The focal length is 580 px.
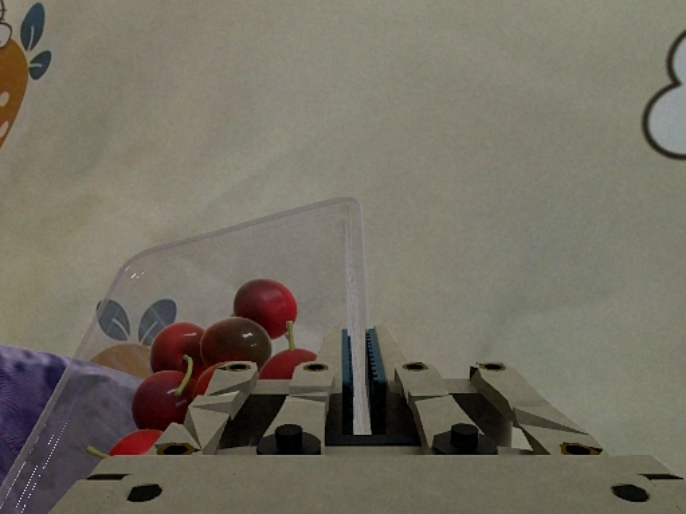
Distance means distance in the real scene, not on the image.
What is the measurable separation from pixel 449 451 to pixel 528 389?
0.038 m

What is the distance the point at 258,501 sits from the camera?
71 mm

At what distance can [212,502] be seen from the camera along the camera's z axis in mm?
70

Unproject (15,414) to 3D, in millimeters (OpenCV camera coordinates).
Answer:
(-183, 88, 323)

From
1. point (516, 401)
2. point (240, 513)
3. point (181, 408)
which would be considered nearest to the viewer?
point (240, 513)

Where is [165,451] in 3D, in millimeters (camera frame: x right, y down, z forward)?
(-29, 32, 94)

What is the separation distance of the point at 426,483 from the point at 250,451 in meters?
0.040

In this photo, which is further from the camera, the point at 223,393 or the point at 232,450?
the point at 223,393

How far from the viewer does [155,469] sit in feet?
0.258

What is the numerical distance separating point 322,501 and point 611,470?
40mm

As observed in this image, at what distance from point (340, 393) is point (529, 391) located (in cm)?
4.1

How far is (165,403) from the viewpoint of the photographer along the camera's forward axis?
0.235 metres

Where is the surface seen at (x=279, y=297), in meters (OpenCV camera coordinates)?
(-0.030, 0.019, 0.273)

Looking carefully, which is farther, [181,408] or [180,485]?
[181,408]

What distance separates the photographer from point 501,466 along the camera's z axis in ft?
0.261

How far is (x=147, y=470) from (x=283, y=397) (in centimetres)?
5.6

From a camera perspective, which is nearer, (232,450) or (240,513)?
(240,513)

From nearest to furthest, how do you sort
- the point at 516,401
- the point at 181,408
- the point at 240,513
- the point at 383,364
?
the point at 240,513 < the point at 516,401 < the point at 383,364 < the point at 181,408

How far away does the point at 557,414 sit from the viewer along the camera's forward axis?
4.28 inches

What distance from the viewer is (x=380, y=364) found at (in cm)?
15.9

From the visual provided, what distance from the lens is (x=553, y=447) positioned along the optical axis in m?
0.095

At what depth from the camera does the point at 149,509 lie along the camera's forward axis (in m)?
0.069
